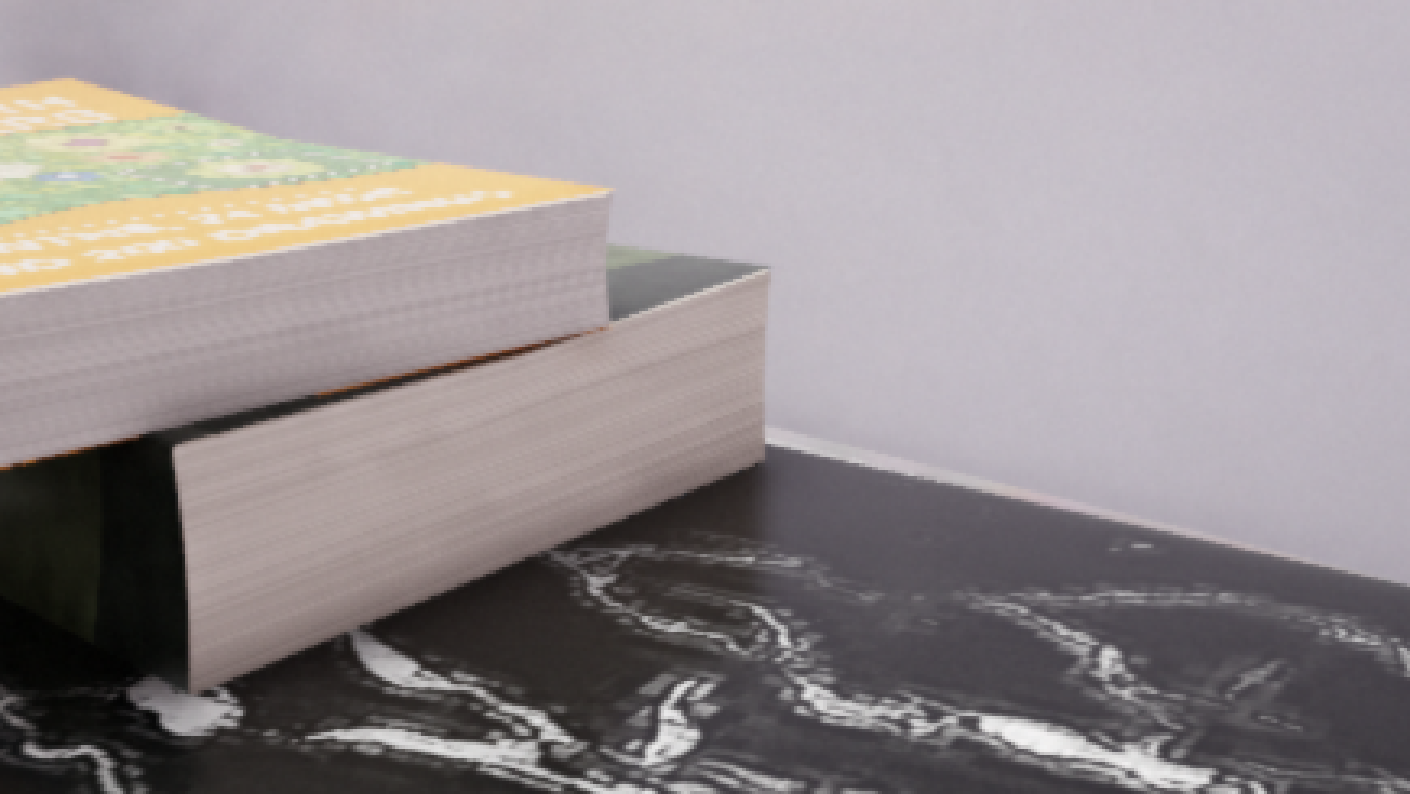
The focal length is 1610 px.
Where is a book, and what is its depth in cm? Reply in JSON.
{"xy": [251, 533], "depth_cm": 21.7}
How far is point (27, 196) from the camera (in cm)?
25.5
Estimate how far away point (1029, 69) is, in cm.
34.7
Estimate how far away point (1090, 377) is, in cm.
35.4
